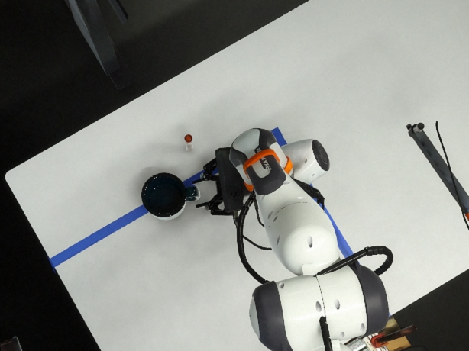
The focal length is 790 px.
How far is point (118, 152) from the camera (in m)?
1.912
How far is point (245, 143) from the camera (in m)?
1.525
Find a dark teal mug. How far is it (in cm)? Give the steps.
Location: (171, 198)
Opposite edges: (143, 185), (184, 206)
Apparent size = sqrt((184 - 143)^2 + (206 - 185)^2) = 46 px
True size ≈ 10.7 cm
Distance = focal length * true size / apparent size = 790 * 10.7 / 46 = 183.8 cm
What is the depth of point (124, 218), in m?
1.884
